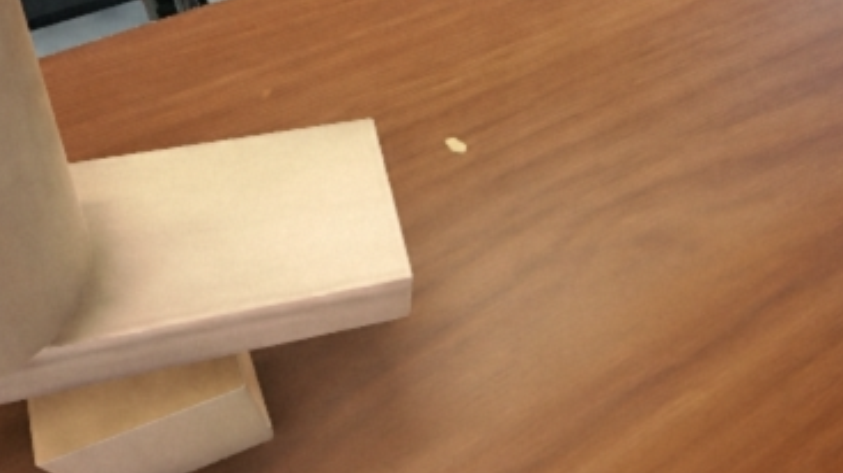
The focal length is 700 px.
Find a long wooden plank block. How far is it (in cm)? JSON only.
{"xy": [315, 210], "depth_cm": 10.0}
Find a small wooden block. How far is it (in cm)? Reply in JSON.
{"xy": [210, 425], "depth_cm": 10.7}
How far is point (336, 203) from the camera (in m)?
0.10
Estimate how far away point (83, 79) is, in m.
0.17
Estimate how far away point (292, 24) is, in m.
0.18
